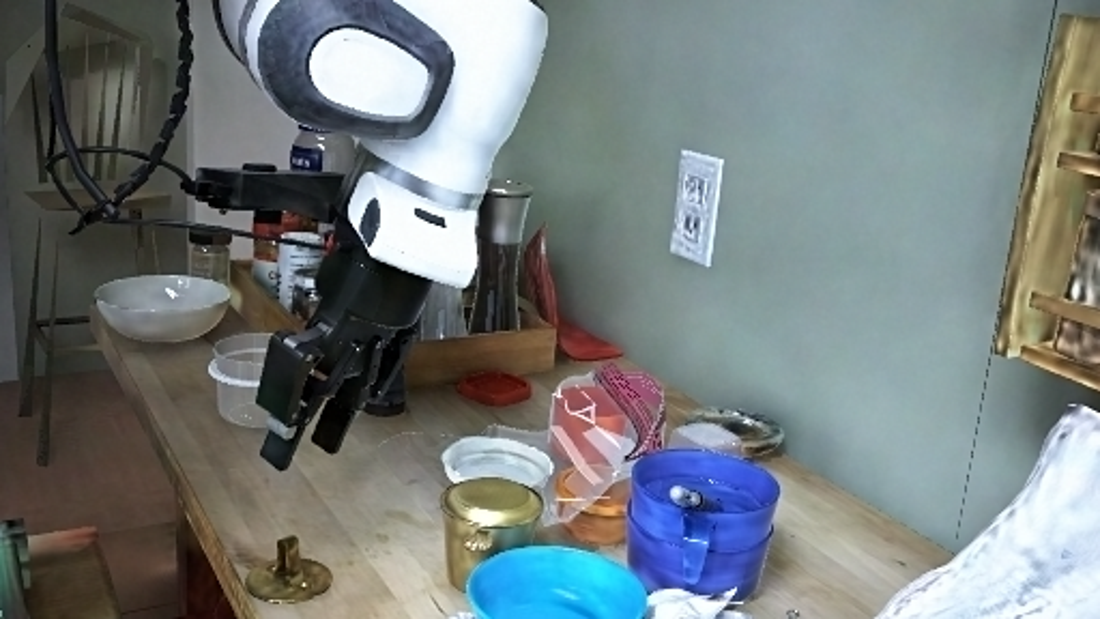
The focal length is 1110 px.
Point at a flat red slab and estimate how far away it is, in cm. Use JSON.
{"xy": [600, 349], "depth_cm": 131.3}
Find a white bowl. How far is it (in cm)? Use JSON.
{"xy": [181, 319], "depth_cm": 118.2}
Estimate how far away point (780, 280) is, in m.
1.069
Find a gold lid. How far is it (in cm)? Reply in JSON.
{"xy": [288, 577], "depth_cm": 78.2}
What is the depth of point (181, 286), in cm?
130.1
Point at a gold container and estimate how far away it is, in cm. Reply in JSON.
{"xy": [478, 514], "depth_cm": 75.9}
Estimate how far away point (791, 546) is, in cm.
88.8
